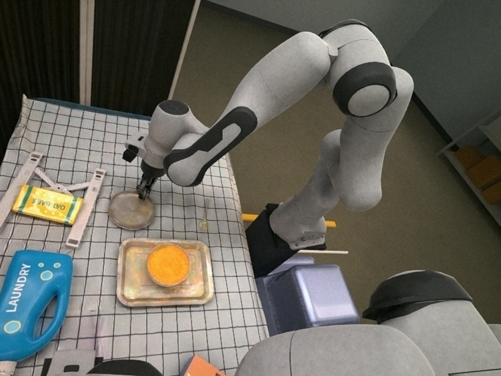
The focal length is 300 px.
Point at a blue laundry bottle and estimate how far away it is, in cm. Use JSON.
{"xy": [20, 294], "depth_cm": 63.4}
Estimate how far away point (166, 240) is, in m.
0.872
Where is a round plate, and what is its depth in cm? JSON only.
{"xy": [135, 207], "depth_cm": 91.7}
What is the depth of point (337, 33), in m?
0.570
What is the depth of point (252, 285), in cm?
90.9
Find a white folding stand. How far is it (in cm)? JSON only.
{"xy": [86, 210], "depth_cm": 84.0}
